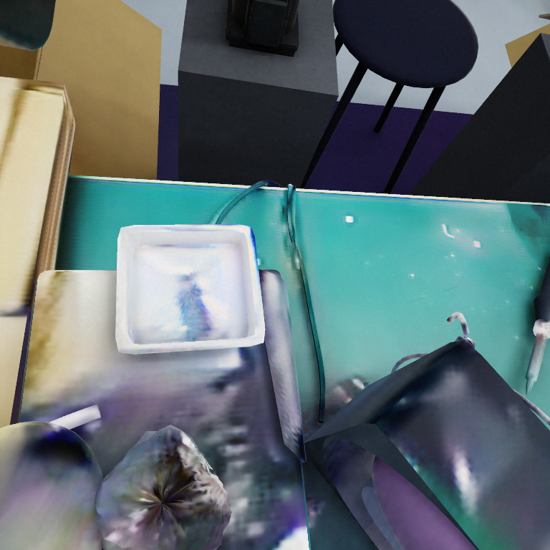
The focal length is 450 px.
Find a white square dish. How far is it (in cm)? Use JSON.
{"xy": [207, 263], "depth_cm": 21.2}
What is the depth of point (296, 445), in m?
0.185
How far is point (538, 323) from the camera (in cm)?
32.4
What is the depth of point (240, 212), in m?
0.331
